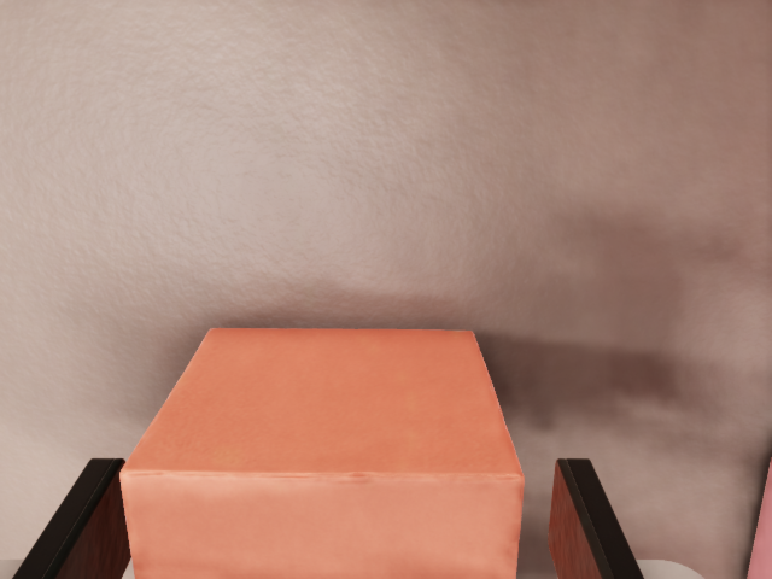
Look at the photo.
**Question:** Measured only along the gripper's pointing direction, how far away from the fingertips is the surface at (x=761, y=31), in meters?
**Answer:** 0.02m more.

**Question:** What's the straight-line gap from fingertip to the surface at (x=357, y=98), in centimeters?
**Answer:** 8cm away.

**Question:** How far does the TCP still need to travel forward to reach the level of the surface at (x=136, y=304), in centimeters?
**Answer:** Close to 2cm.

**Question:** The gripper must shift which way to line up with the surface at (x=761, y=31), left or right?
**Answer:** Right, no doubt.

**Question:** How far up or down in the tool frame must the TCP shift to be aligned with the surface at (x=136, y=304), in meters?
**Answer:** The gripper should go 0.03m up.

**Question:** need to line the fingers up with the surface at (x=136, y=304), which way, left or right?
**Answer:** Left, that's it.

